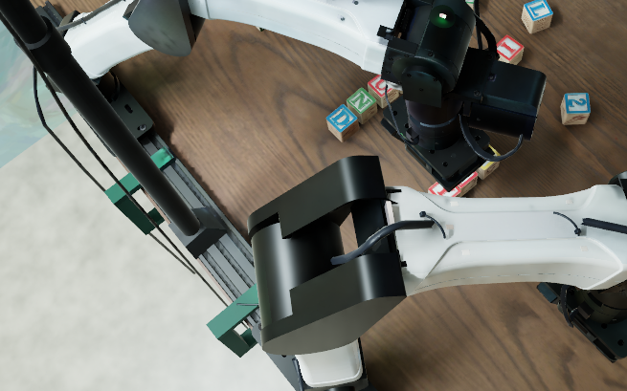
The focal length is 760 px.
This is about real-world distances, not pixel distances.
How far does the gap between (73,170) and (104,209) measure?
0.471 ft

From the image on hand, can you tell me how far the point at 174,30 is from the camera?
0.70 metres

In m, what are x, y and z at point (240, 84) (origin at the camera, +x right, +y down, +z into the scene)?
(-0.101, -0.155, 1.070)

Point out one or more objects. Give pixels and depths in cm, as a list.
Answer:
- letter block (338, 123): 99.1 cm
- number block (578, 106): 95.5 cm

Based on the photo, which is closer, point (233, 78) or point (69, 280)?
point (233, 78)

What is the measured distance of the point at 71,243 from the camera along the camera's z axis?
1837 mm

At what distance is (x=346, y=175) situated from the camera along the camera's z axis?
1.505 ft

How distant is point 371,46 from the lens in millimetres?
630

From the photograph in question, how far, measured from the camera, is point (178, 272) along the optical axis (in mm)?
1771

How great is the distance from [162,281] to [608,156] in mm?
1114

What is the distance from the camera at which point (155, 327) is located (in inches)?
68.06

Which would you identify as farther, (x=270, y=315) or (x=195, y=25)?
(x=195, y=25)

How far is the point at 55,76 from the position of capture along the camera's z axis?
1.969 feet

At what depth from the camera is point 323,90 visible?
1048 millimetres

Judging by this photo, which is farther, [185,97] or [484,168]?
[185,97]

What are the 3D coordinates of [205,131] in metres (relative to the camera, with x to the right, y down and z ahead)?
(-0.148, -0.088, 1.049)

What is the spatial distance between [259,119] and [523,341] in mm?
449

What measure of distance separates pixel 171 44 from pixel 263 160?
0.32m
